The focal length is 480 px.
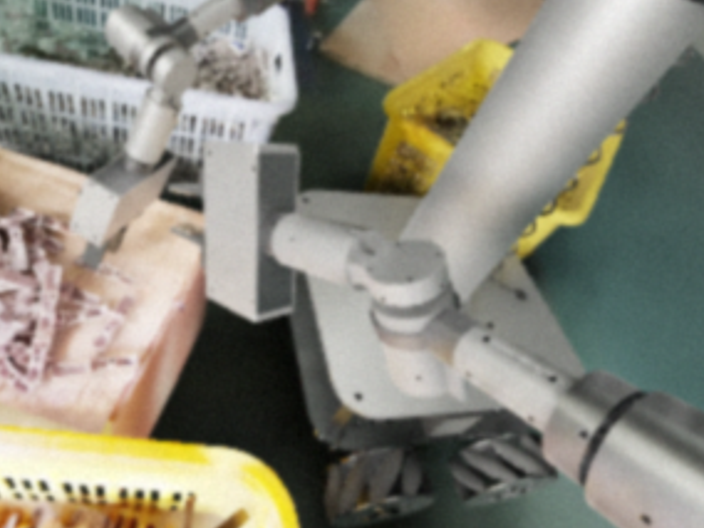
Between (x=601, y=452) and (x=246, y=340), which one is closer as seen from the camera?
(x=601, y=452)

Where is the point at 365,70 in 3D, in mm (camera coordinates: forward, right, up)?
(2099, 35, 860)

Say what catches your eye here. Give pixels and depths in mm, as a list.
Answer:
- yellow crate (440, 73): 1483 mm

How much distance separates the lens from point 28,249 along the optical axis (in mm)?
643

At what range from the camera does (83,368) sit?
1.886ft

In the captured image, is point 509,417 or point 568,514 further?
point 568,514

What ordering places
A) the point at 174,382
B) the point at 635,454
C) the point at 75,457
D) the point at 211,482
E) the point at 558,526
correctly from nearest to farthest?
1. the point at 635,454
2. the point at 75,457
3. the point at 211,482
4. the point at 174,382
5. the point at 558,526

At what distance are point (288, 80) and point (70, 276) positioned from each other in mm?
706

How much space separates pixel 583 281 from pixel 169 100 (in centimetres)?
146.7

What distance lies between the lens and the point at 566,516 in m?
1.078

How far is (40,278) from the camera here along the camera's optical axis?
24.00 inches

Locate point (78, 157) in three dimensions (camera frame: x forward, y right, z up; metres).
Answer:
(1.076, -0.669, 0.261)

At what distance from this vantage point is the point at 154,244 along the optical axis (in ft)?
2.415

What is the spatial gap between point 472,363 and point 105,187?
1.470 ft

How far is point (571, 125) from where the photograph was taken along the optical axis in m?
0.585

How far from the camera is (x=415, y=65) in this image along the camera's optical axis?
2.261 m

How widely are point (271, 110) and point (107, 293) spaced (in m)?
0.566

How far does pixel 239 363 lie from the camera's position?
3.355ft
